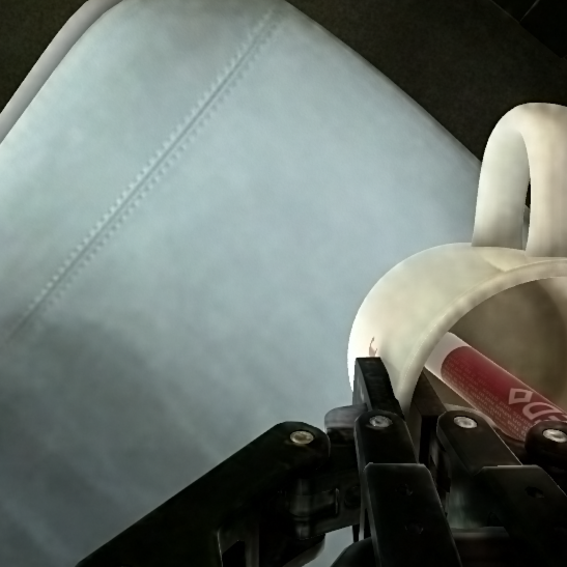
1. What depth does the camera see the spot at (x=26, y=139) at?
Roughly 273 mm.
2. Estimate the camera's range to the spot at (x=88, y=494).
337 mm or so.
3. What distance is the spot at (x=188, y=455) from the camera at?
Its depth is about 332 mm.
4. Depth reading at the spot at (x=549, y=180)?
146 mm or so.
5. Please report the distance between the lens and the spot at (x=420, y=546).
81 mm or so.
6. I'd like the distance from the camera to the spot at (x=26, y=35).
That's 922 mm.
